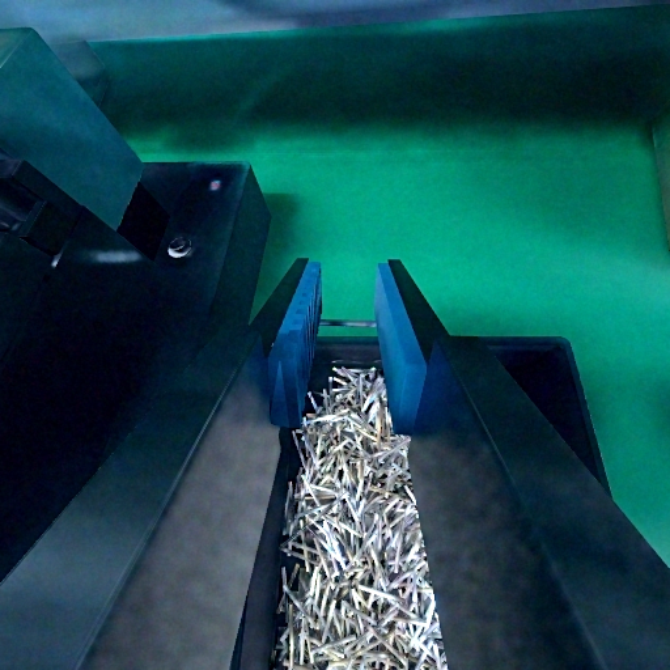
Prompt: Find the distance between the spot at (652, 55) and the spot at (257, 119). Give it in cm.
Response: 42.7 cm

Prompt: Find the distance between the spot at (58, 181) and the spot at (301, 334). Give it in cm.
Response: 15.5 cm

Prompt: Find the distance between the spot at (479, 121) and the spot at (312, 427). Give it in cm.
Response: 33.7 cm

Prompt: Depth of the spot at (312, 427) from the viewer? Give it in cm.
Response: 18.0 cm

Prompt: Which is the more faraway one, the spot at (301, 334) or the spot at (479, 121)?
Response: The spot at (479, 121)

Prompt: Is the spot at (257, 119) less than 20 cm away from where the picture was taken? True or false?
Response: False

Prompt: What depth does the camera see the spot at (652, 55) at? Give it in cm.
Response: 28.6 cm

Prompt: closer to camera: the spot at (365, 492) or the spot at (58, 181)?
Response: The spot at (58, 181)

